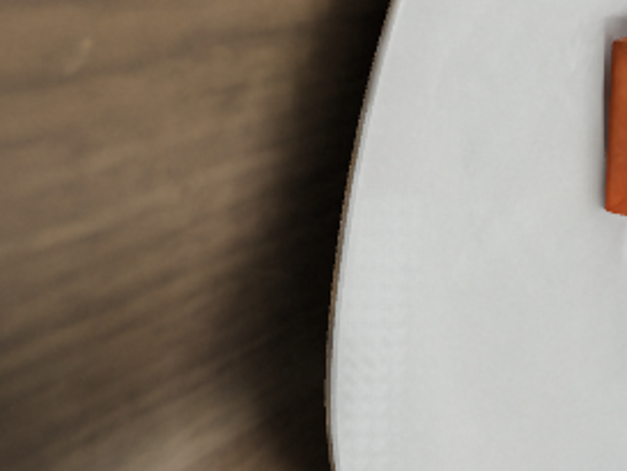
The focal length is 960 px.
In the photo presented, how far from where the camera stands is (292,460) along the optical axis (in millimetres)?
190

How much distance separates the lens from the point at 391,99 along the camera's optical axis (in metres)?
0.168

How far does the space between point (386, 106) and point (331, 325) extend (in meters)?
0.040

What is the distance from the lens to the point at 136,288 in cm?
15.1

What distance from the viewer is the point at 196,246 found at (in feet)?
0.523

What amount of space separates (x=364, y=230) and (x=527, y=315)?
11.1cm

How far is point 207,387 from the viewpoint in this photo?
0.548 feet

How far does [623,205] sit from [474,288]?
0.269ft

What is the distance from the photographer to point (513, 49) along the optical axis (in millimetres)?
226

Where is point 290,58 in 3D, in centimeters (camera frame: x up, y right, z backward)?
(3.1, -0.3, -17.0)

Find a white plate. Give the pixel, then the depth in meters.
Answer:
(499, 104), 0.225 meters

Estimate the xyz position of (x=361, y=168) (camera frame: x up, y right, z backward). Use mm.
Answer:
(11, 8, -157)

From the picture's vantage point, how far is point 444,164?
0.673 feet

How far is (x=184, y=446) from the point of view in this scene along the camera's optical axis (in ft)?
0.541
